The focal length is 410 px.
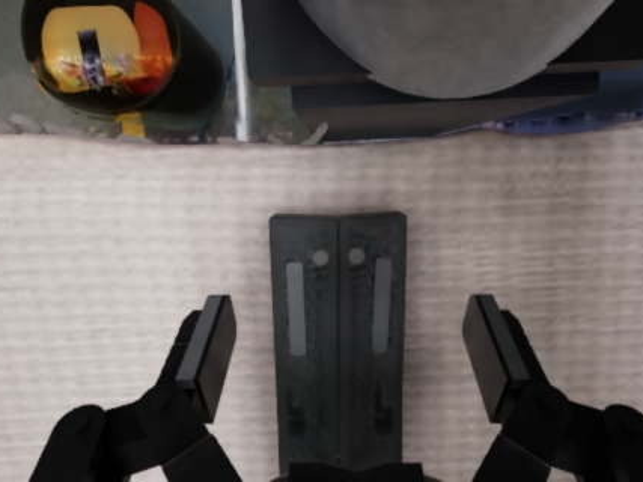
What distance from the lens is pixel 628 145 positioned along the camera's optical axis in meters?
0.182

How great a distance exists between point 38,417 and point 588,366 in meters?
0.285

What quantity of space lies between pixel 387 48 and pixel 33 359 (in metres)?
0.221

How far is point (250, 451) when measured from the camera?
0.217m

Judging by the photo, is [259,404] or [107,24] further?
[107,24]

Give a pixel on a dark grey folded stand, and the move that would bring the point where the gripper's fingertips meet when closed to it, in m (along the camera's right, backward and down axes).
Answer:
[365,298], offset (0.009, -0.029, 0.004)

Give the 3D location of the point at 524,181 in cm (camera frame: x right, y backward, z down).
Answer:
(9.6, -18.6, -2.8)

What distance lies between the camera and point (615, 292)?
0.195 metres

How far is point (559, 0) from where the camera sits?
99 millimetres

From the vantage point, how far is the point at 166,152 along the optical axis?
0.191 meters

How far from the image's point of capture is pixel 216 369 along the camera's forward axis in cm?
12.9

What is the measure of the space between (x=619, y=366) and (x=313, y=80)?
0.685 ft

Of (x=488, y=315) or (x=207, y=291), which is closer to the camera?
(x=488, y=315)

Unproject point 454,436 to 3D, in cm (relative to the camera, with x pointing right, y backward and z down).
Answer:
(7.1, -21.3, 10.4)

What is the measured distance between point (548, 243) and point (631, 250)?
42 millimetres

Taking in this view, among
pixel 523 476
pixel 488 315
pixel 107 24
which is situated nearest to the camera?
pixel 523 476

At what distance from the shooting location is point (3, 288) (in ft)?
0.666

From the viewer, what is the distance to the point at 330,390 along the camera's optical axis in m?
0.192
